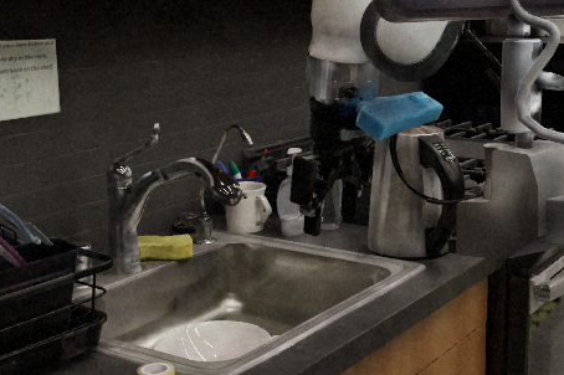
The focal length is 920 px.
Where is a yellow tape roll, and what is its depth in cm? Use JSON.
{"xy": [162, 374], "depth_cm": 110.5}
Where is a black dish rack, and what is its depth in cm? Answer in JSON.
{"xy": [42, 356], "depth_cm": 112.0}
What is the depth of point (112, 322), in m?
1.492
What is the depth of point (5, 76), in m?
1.465
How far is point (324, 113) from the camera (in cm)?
109.4
